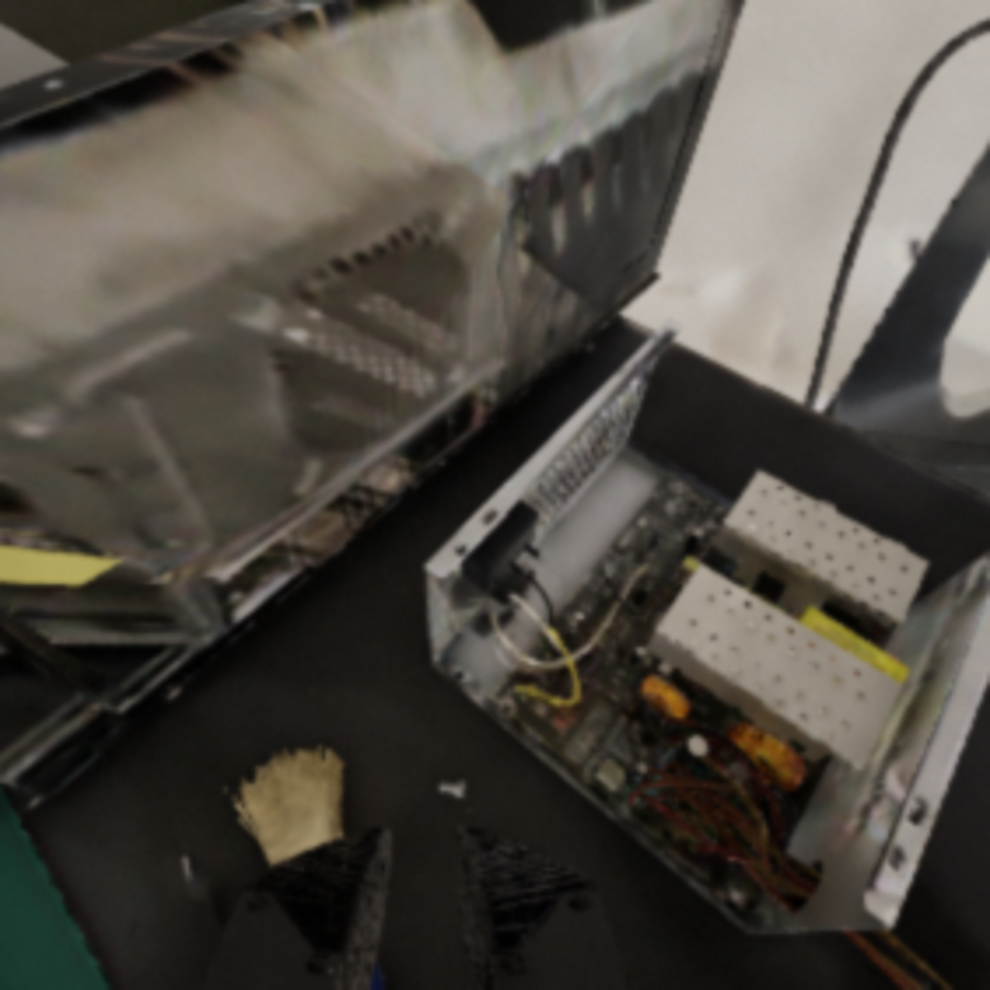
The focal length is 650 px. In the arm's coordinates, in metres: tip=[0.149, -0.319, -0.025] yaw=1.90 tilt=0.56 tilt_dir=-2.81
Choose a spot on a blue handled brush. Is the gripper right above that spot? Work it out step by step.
Blue handled brush: at (299, 806)
Going straight down, the gripper lands at: (426, 862)
Gap right in the picture ≈ -0.045 m
Gap up in the picture ≈ 0.016 m
Picture right, in the arm's axes = (cos(yaw), sin(yaw)) = (cos(1.90), sin(1.90)) = (-0.323, 0.946)
Picture up, in the arm's axes = (-sin(yaw), cos(yaw)) = (-0.946, -0.323)
Move = gap right × picture right + gap up × picture up = -0.045 × (-0.323, 0.946) + 0.016 × (-0.946, -0.323) = (-0.001, -0.048) m
Target = tip + move = (0.149, -0.319) + (-0.001, -0.048) = (0.148, -0.367) m
Length of the move = √((-0.001)² + (-0.048)²) = 0.048 m
Lined up (within 0.02 m)? 0.048 ≥ 0.02, so no
